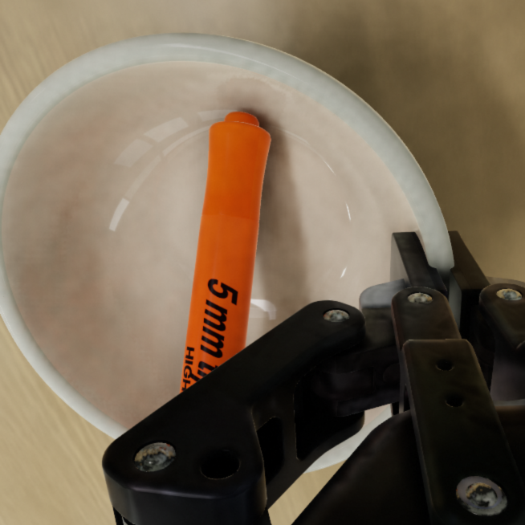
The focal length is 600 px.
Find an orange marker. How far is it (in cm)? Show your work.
Location: (221, 327)
Edge pixels: (190, 302), (249, 310)
Apparent size = sqrt((249 - 190)^2 + (310 - 302)^2) = 60 px
Actual size: about 1.8 cm
Distance from the camera = focal length * actual size / apparent size = 600 * 1.8 / 60 = 18.0 cm
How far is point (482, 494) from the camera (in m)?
0.072
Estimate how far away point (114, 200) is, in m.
0.201
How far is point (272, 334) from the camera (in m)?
0.115
